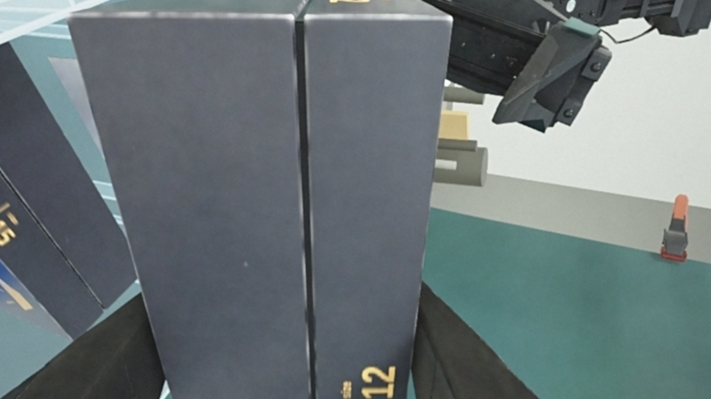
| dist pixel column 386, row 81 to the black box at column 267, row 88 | 0.7in. |
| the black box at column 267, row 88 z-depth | 2.5in. |
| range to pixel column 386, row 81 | 2.5in. |
